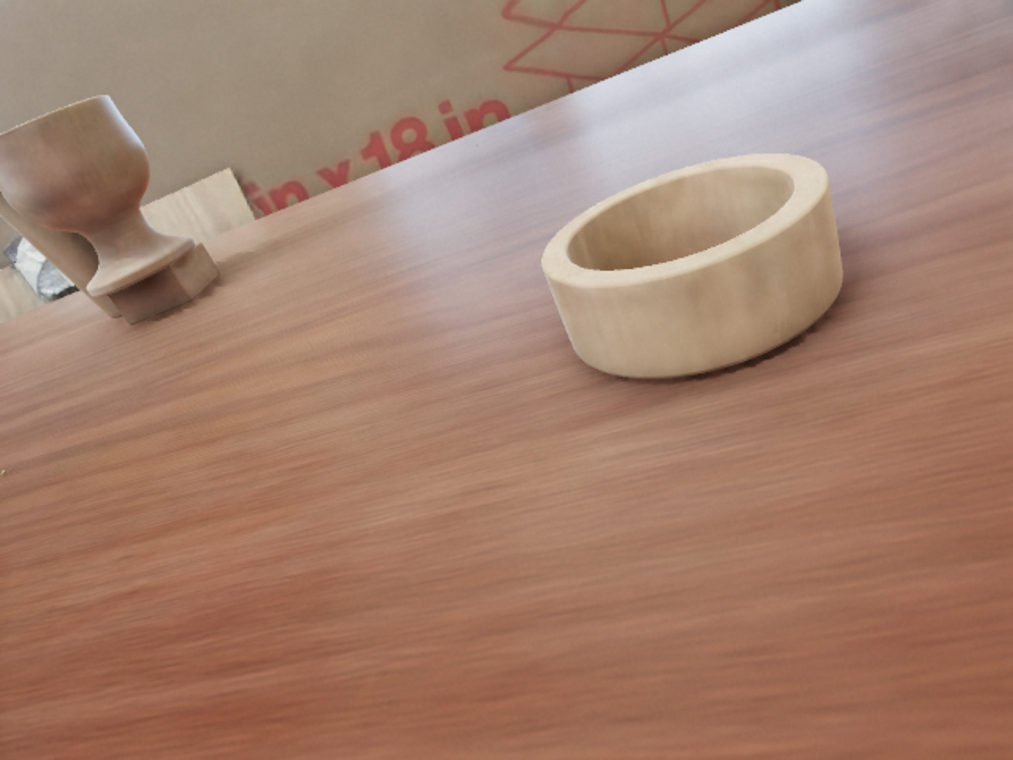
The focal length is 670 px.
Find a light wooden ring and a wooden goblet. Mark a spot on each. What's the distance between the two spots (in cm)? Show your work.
Light wooden ring: pixel (749, 227), depth: about 10.8 cm
Wooden goblet: pixel (65, 186), depth: about 21.7 cm
Gap in the image plane: about 18.7 cm
Depth gap = 21.7 - 10.8 = 10.9 cm
Straight-line distance = sqrt(gap in the image plane^2 + depth gap^2) = sqrt(18.7^2 + 10.9^2) = 21.6 cm
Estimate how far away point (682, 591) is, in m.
0.061
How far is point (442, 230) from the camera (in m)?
0.201
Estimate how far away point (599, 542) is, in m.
0.070
